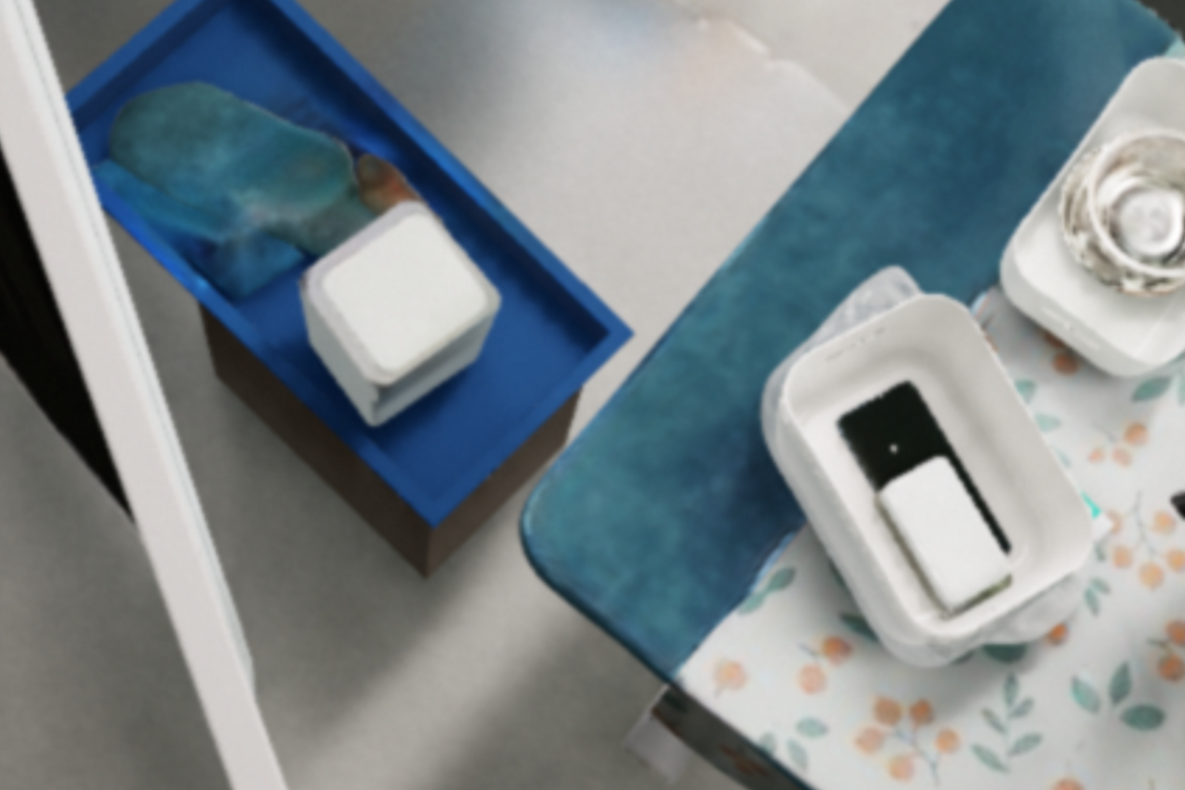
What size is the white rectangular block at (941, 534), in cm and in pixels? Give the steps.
Actual size ≈ 11.6 cm
Edges: (905, 473), (981, 601)
Apparent size = √((981 - 905)² + (601 - 473)²) = 149 px
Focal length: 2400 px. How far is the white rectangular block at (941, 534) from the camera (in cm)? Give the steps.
Depth = focal length × actual size / apparent size = 2400 × 11.6 / 149 = 186.8 cm
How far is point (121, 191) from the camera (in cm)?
219.0
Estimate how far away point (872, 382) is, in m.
1.906
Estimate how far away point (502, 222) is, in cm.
221.7
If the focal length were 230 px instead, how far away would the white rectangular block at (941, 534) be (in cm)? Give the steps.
Depth = focal length × actual size / apparent size = 230 × 11.6 / 149 = 17.9 cm
